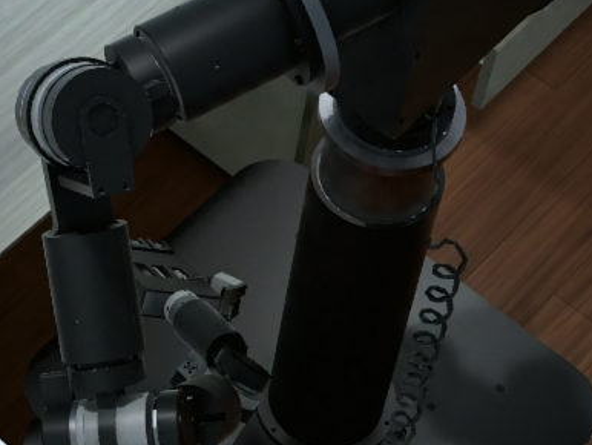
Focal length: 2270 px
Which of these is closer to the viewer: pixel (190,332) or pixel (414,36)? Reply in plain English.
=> pixel (414,36)
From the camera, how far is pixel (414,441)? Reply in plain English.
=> It's roughly 3.04 m from the lens.
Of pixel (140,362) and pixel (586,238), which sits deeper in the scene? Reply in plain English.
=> Pixel (586,238) is farther.
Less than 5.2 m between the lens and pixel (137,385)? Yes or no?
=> yes
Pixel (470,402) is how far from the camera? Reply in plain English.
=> Estimated at 3.09 m.
